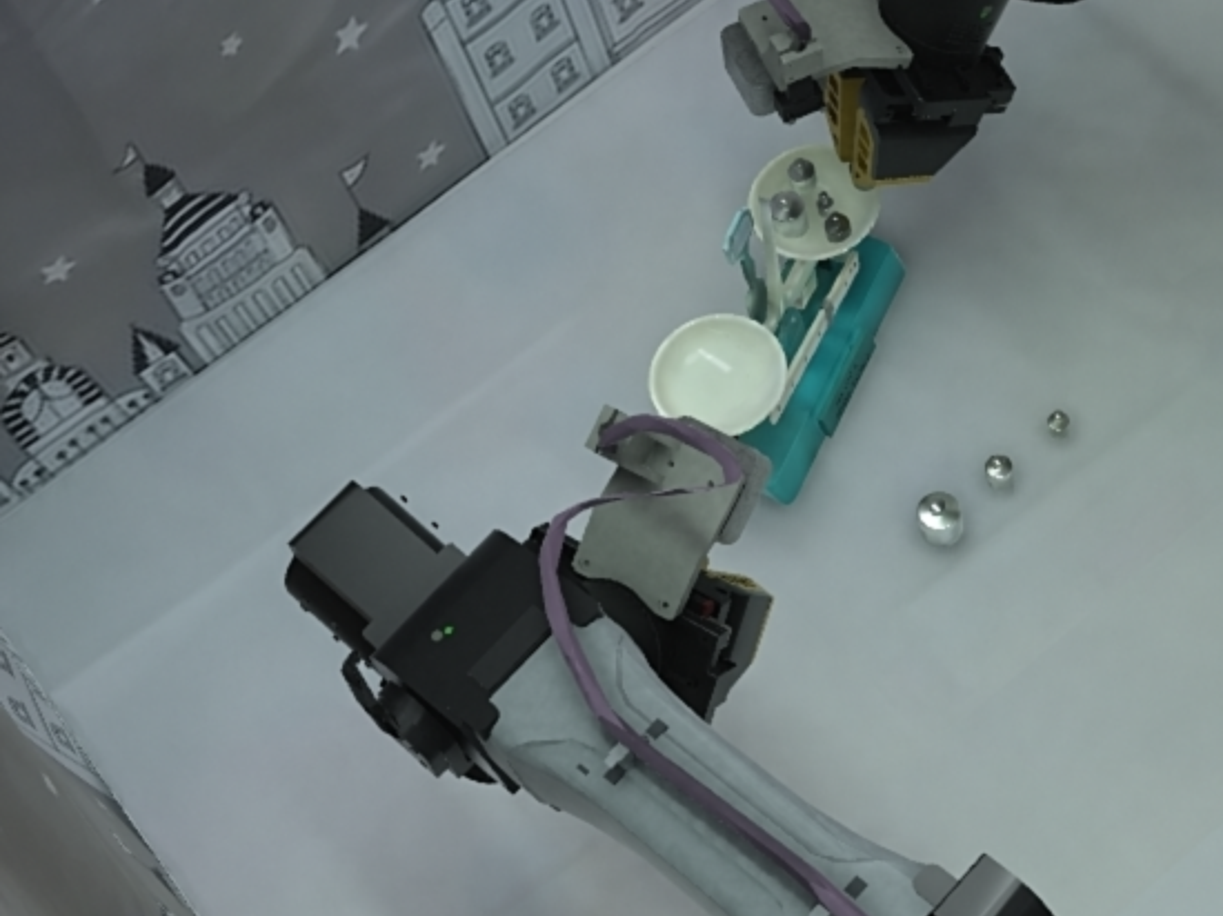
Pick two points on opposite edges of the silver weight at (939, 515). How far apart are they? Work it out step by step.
Real size ≈ 2.9 cm
Edges: (939, 491), (939, 546)
Apparent size = 546 − 491 = 55 px
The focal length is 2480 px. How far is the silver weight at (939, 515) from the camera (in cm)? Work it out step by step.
Depth = focal length × real size / apparent size = 2480 × 2.9 / 55 = 130.8 cm
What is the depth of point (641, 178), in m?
1.424
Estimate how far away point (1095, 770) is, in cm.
125.1
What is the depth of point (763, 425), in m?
1.328
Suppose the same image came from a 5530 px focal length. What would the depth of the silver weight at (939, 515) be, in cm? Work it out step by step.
Depth = focal length × real size / apparent size = 5530 × 2.9 / 55 = 291.6 cm
